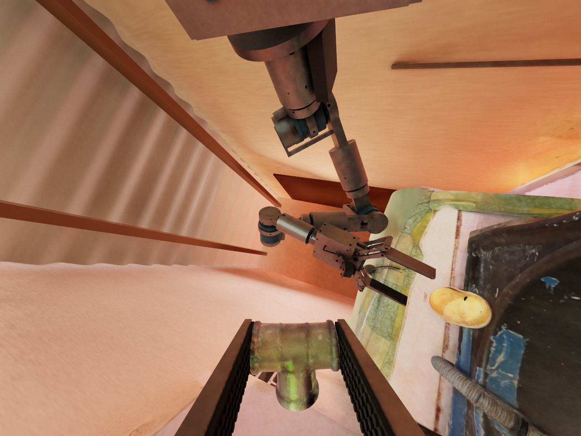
Q1. When you look at this photo, can you tell me which of the two, the tee fitting near (295,366) or the oval soap dish near (455,310), is positioned farther away from the camera that took it?
A1. The oval soap dish.

Q2. How far into the scene is the surface at (111,48), counting from the camera in inches?
A2. About 34.6 in.

Q3. Less than 5 in between the lens and the surface at (375,7)?
A3. Nope.

Q4. Between the grey ribbed hose near (483,398) and the tee fitting near (295,366), how far is it in inches?
A4. About 15.6 in.

Q5. what's the gap in depth from the grey ribbed hose near (483,398) to the thin brown bar near (494,65)
(Unit: inches)
A5. About 14.9 in.

Q6. When you look at this picture and think about how far things are from the camera, which would you say is nearer, the surface at (267,43) or the surface at (450,378)?
A6. The surface at (267,43).

